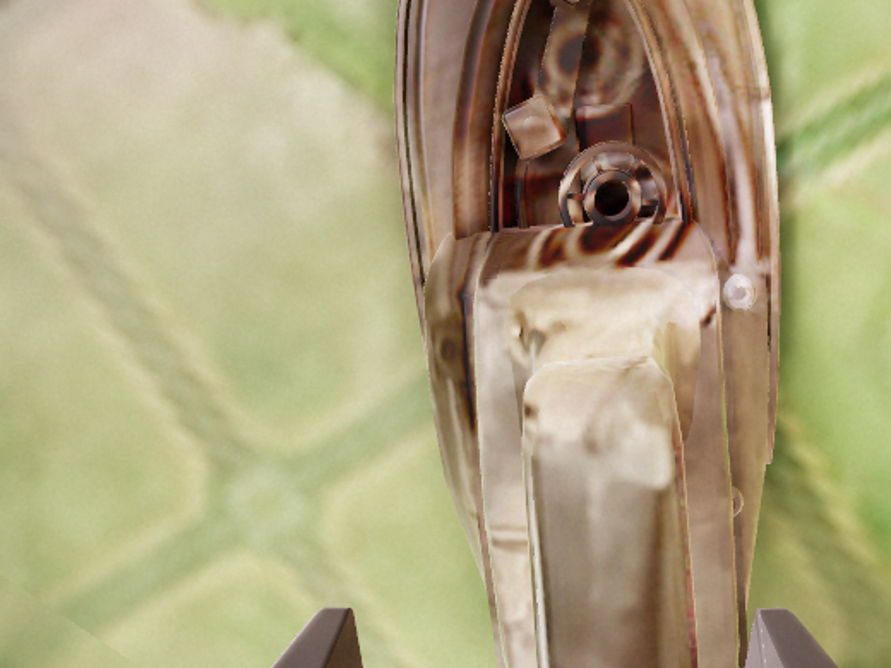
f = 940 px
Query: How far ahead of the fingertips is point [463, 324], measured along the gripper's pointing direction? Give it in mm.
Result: Approx. 142 mm.
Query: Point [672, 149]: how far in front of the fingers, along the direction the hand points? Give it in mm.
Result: Approx. 166 mm.
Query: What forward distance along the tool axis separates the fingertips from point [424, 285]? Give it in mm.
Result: Approx. 170 mm.
